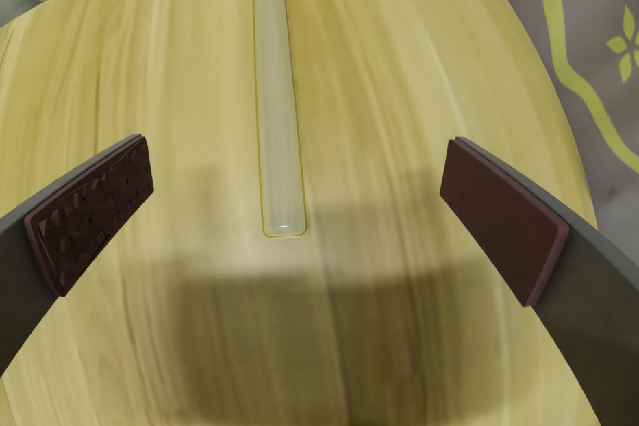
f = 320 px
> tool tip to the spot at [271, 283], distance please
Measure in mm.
Approximately 66 mm
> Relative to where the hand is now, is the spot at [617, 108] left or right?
Right
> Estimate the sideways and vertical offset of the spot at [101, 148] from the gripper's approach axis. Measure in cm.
Left 11.0 cm, down 1.2 cm
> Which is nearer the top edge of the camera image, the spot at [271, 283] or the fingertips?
The fingertips
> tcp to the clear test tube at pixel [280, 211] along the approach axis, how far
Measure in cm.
Approximately 2.0 cm
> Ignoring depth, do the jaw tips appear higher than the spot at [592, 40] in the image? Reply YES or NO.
NO
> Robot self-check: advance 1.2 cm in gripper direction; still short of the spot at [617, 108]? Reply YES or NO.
YES
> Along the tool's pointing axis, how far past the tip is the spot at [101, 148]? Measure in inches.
Approximately 2.3 in
